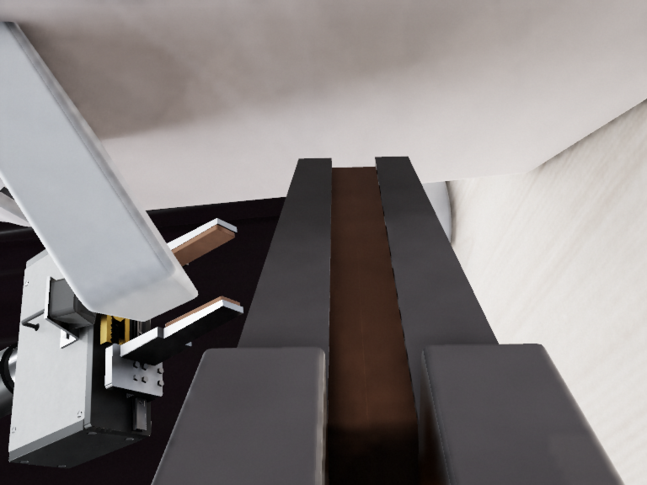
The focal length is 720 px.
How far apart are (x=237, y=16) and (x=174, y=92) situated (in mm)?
24

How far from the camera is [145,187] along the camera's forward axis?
15.4 cm

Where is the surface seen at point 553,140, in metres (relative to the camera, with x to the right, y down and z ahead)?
(0.050, -0.022, 0.157)

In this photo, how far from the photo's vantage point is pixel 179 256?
1.435 ft

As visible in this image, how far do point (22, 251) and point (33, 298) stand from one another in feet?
4.263

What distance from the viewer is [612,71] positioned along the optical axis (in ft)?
0.377

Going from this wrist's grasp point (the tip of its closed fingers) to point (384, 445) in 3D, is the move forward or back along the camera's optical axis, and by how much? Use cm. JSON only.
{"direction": "back", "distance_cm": 4.5}

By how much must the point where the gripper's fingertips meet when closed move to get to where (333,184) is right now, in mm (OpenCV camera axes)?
(-3, -4, -9)

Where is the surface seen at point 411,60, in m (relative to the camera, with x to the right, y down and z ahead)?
(0.012, -0.025, 0.099)

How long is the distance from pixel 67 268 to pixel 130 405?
385 millimetres

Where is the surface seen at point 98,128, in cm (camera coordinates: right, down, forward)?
(-3.5, -1.8, 11.1)

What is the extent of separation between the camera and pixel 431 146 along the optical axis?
149 mm

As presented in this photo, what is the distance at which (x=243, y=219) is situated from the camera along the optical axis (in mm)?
1714

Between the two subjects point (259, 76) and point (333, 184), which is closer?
point (333, 184)

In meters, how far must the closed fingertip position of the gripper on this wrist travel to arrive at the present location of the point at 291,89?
0.030

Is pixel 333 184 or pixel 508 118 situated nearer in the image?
pixel 333 184

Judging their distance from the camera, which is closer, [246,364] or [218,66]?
[246,364]

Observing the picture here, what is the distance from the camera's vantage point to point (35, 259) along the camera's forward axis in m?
0.507

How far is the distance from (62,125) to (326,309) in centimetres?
3.9

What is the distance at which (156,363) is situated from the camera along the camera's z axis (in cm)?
43.9

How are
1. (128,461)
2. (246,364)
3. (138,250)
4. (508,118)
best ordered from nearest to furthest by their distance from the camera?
(246,364), (138,250), (508,118), (128,461)

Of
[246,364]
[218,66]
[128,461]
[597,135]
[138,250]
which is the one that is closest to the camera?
[246,364]

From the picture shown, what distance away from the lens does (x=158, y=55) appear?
0.087 meters

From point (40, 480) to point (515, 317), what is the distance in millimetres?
1554

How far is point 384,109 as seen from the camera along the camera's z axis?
0.120 m

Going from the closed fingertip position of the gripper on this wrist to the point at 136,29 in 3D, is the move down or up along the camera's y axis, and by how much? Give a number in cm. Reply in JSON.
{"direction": "up", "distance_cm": 2.2}
